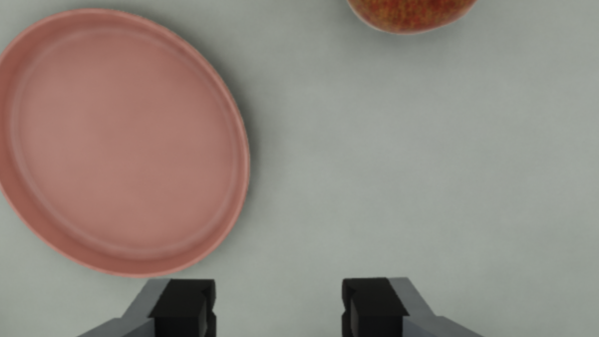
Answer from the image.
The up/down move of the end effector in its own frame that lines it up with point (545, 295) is 9.3 cm down.
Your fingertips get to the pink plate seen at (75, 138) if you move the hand 15.4 cm to the left, 1.9 cm up and 18.8 cm forward.
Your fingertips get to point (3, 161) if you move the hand 21.1 cm to the left, 0.1 cm up and 19.0 cm forward.
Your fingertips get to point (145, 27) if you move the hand 8.7 cm to the left, 9.5 cm up and 15.5 cm forward.
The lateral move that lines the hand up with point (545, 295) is 19.2 cm to the right.
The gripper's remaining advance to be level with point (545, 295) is 16.5 cm.
